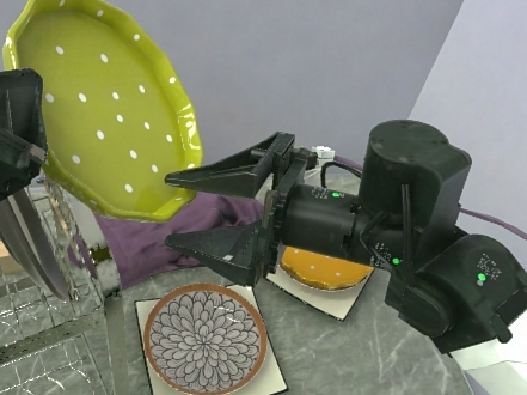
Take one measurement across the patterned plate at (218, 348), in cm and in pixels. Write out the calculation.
Actual size ≈ 20.5 cm
Edge pixels: (143, 340), (267, 340)
Size in pixels = 267 - 143 = 124 px
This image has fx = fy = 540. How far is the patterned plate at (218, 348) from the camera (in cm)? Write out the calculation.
Depth = focal length × actual size / size in pixels = 540 × 20.5 / 124 = 89.3 cm
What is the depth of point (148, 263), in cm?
98.9
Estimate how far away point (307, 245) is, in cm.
45.4
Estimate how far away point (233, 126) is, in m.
1.083
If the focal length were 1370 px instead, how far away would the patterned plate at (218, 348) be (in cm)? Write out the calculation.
Depth = focal length × actual size / size in pixels = 1370 × 20.5 / 124 = 226.5 cm
